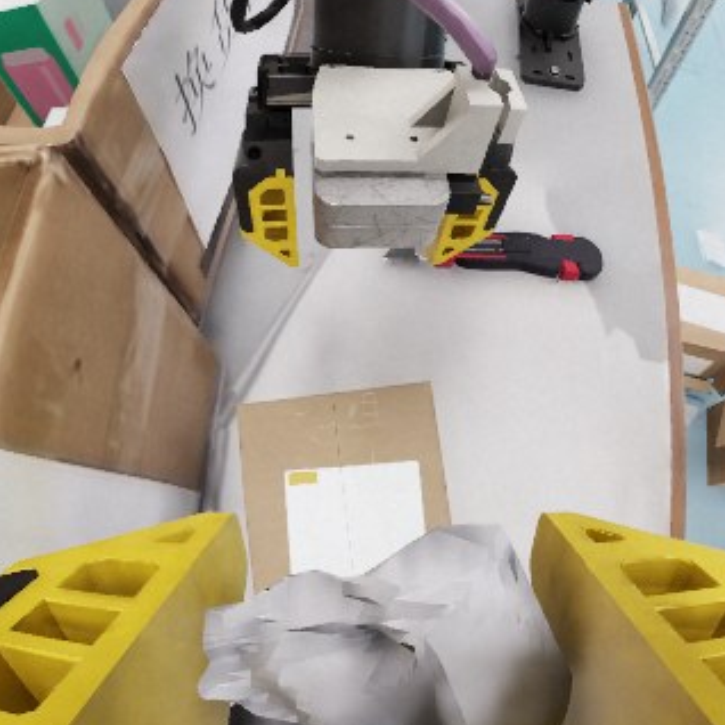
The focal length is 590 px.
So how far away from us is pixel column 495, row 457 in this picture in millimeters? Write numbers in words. four hundred fifty-two millimetres
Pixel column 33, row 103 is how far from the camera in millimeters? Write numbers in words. three hundred seventy-one millimetres
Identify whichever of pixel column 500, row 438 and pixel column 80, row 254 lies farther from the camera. pixel column 500, row 438
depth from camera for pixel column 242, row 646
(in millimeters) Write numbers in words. seventy-six millimetres
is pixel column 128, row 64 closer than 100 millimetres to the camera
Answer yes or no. no
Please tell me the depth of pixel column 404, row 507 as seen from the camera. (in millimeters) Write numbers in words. three hundred eight millimetres
